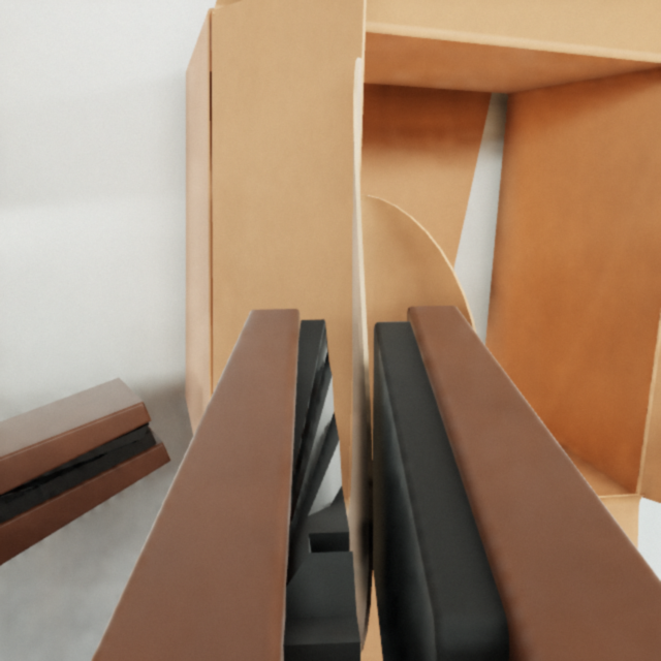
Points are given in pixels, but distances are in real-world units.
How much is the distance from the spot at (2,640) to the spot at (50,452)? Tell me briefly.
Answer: approx 12.4 cm
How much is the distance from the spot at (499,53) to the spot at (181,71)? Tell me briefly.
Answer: approx 9.2 cm
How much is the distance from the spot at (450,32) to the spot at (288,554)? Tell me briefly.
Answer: approx 11.7 cm
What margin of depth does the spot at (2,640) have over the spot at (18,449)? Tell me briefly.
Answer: 9.1 cm, approximately.
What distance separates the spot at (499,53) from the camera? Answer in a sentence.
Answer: It's about 14.8 cm away.
